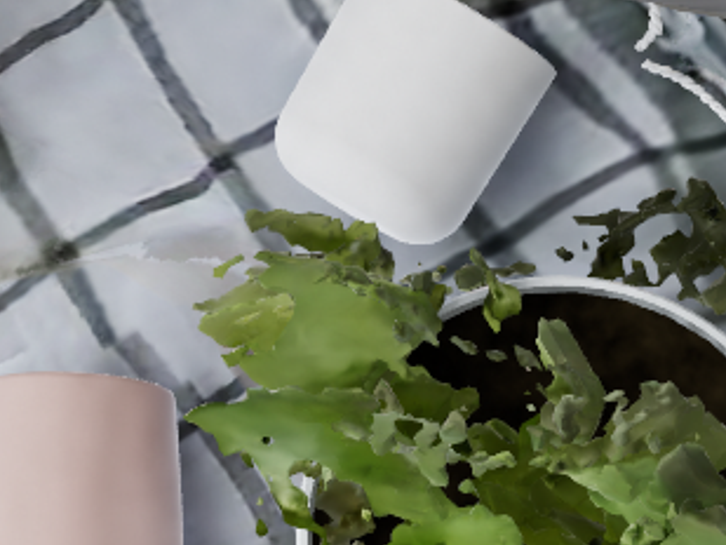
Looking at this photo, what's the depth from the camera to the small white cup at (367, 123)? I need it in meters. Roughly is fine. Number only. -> 1.7
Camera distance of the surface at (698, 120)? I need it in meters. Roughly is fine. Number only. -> 1.7
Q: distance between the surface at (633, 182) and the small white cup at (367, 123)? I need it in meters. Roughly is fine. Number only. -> 0.1
